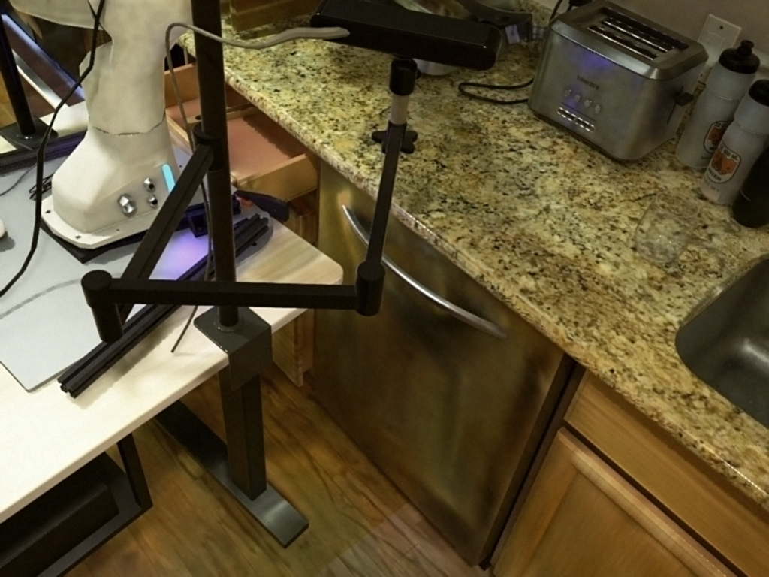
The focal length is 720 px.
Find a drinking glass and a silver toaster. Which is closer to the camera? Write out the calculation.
Drinking glass: pixel (674, 234), depth ≈ 110.7 cm
Silver toaster: pixel (607, 106), depth ≈ 130.8 cm
Depths: 110.7 < 130.8
Closer: drinking glass
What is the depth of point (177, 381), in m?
0.944
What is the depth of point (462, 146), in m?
1.359
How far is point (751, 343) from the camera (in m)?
1.358
